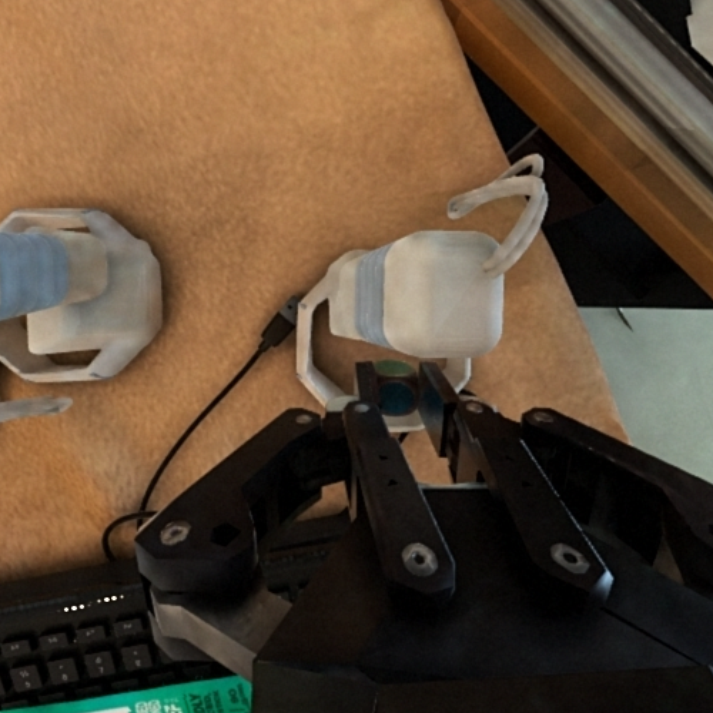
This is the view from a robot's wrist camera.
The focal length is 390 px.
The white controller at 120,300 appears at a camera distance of 0.179 m.
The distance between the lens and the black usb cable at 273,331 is 0.212 m.
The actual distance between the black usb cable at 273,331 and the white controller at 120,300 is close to 0.077 m.
